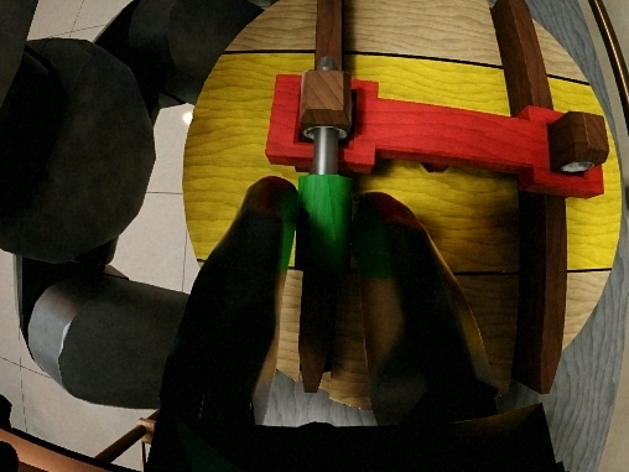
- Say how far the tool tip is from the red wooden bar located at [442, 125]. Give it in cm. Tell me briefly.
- The red wooden bar located at [442, 125] is 4.5 cm away.
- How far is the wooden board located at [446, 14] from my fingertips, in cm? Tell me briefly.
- 11.4 cm from the fingertips.
